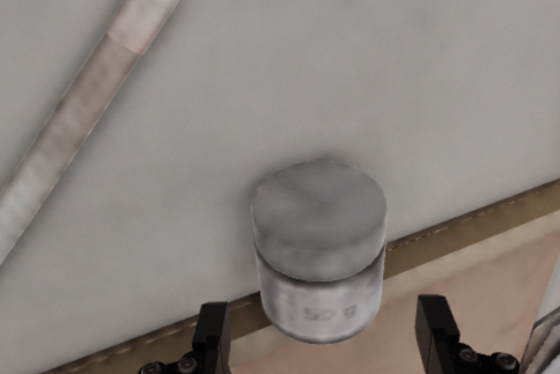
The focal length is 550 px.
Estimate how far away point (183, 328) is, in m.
0.24
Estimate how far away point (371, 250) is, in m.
0.19
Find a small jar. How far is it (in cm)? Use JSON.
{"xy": [343, 302], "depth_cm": 19.9}
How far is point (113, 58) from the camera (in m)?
0.15
